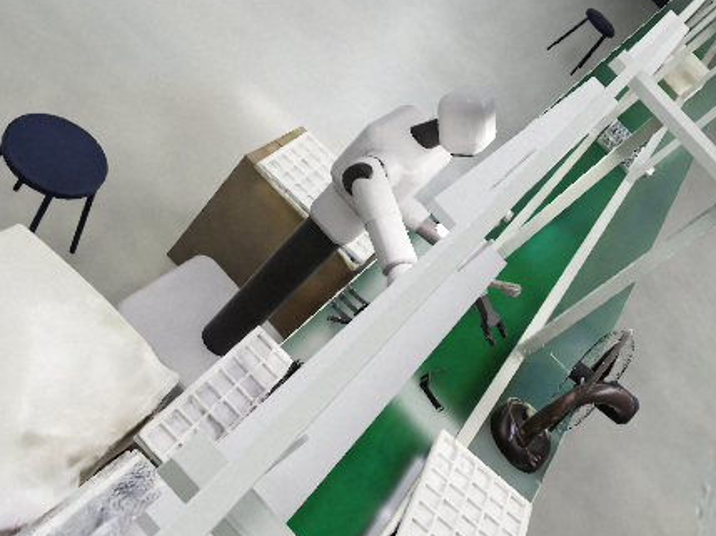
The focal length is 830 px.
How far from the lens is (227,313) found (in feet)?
8.588

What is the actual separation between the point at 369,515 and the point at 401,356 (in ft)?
3.475

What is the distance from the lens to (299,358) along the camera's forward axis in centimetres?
223.7

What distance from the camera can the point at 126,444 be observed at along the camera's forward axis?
198.1cm

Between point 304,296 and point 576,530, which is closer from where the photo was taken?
point 304,296

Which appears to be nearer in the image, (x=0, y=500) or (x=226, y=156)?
(x=0, y=500)

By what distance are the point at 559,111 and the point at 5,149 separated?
5.208ft

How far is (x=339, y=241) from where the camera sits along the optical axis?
7.417ft

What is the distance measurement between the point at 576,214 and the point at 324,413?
2.992 m

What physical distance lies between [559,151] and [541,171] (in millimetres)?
127

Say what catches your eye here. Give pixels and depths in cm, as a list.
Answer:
- white frame post [576, 191]: 250.1 cm

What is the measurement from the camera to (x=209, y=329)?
269.4 centimetres

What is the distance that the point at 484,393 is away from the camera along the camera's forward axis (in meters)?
2.623

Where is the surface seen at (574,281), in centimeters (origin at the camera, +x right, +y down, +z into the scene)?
(89.5, 5.5, 340.0)

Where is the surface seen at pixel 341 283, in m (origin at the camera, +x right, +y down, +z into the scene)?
(-0.057, 0.051, 2.850)

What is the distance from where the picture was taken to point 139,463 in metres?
1.748

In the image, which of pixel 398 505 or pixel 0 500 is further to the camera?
pixel 398 505

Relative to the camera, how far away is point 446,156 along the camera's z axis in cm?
216.3
